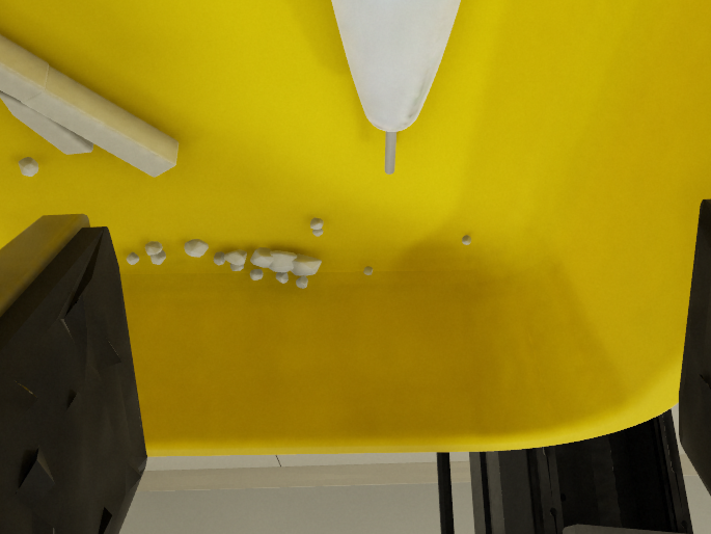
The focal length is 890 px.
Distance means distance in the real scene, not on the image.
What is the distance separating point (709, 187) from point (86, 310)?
0.089 m

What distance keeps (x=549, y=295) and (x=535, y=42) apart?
68mm

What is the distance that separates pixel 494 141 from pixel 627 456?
0.592m

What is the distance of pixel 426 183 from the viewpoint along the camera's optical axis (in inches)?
6.55

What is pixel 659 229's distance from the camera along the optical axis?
138 millimetres

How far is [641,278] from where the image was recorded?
149 mm

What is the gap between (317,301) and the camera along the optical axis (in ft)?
0.634

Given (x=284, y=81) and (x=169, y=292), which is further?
(x=169, y=292)

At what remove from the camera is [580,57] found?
0.437 ft

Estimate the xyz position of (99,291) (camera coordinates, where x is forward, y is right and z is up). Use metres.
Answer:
(0.071, -0.020, -0.002)

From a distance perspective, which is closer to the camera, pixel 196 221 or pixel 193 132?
pixel 193 132

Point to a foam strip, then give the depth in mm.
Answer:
(19, 75), 129 mm

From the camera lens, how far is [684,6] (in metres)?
0.113

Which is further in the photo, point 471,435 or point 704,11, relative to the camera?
point 471,435

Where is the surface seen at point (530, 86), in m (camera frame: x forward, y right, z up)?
(0.141, 0.028, 0.029)

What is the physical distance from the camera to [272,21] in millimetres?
127

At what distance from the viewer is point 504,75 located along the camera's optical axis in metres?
0.138

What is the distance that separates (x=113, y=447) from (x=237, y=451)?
0.124m
